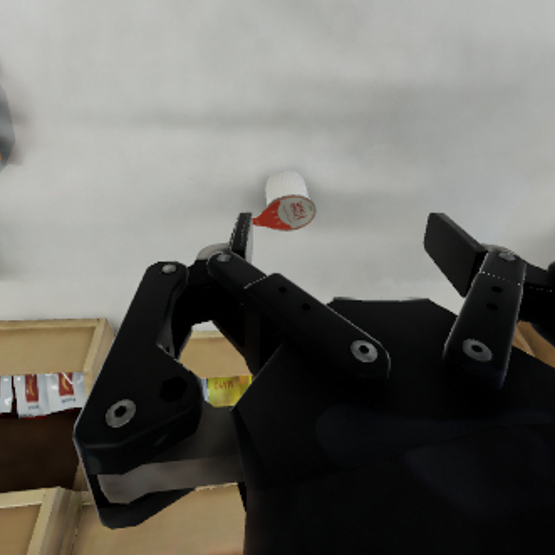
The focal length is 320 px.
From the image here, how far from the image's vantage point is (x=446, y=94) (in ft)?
0.55

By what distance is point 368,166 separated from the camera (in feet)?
0.70

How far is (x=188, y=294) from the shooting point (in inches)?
4.35

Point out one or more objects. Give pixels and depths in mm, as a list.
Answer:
- creamer cup (284, 205): 198 mm

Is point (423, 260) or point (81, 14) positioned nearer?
point (81, 14)

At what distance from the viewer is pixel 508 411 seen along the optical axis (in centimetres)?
7.6

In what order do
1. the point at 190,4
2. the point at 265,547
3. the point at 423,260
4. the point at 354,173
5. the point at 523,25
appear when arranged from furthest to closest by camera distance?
1. the point at 423,260
2. the point at 354,173
3. the point at 523,25
4. the point at 190,4
5. the point at 265,547

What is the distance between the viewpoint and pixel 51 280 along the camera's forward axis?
11.56 inches

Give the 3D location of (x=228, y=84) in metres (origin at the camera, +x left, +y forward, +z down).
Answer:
(0.027, 0.151, -0.109)

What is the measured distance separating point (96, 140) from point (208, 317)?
0.455 feet

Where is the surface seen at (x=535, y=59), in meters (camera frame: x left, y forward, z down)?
(-0.149, 0.154, -0.128)

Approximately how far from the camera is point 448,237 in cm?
13.9

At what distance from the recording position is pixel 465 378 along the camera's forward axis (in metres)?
0.08

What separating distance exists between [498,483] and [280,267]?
0.28 metres

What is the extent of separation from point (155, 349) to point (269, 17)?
0.484 ft

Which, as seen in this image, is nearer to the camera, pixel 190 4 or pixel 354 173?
pixel 190 4

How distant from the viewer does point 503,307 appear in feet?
0.29

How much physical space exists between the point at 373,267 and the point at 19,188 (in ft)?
0.98
